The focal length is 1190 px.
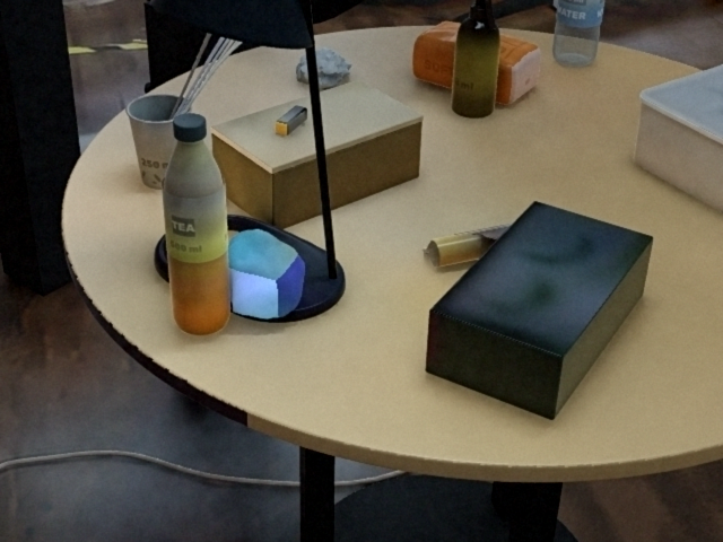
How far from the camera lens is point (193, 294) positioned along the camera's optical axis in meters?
1.185

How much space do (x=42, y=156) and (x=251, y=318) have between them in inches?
51.92

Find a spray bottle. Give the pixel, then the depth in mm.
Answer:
(473, 57), 1596 mm

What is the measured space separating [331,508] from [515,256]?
2.417ft

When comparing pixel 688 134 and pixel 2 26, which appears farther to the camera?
pixel 2 26

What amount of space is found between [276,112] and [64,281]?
128.4 cm

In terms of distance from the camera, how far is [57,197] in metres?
2.489

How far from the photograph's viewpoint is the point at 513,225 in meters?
1.267

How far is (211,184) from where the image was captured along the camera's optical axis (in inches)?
44.47

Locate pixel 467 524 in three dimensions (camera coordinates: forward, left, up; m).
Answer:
(2.005, -0.177, -0.426)

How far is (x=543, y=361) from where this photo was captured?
1092 mm

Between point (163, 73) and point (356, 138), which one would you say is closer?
point (356, 138)

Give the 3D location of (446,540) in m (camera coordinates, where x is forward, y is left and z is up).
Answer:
(1.974, -0.141, -0.446)

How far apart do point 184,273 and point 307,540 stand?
0.790m

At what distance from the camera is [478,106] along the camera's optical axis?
64.41 inches

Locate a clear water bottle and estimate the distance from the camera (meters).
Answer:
[572,32], 1.764 meters

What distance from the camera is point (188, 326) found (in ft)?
3.968

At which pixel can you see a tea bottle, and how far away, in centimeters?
(200, 300), 118.9 centimeters

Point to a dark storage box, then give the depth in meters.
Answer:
(580, 295), 1.162 meters

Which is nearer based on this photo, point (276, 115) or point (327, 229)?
point (327, 229)

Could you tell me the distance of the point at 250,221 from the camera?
1.378m
